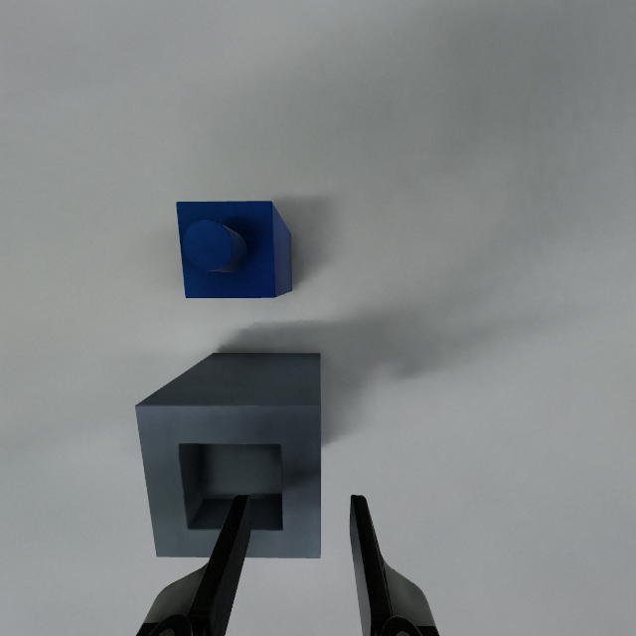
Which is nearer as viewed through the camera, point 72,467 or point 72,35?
point 72,35

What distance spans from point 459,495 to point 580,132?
0.305m

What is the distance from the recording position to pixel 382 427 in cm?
19.8

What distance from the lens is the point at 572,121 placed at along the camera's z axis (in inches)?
6.23

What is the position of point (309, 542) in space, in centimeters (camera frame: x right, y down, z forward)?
(-0.5, 12.0, 12.0)

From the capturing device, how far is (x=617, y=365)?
0.187 metres

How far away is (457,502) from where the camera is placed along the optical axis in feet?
0.688

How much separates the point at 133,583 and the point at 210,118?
16.98 inches

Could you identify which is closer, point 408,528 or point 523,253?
point 523,253

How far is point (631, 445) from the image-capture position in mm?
199

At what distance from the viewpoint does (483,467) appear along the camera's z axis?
0.203m

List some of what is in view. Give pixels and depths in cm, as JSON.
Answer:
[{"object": "grey hollow block", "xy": [232, 424], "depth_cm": 10.9}, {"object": "blue block", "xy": [213, 267], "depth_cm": 8.9}]

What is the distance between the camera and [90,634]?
0.240 metres

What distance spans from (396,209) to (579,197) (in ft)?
0.444

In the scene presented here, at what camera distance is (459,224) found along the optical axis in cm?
17.0

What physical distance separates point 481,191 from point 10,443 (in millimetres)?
451

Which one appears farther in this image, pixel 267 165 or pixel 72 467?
pixel 72 467

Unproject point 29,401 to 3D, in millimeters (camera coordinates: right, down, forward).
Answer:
(-252, 73, 196)
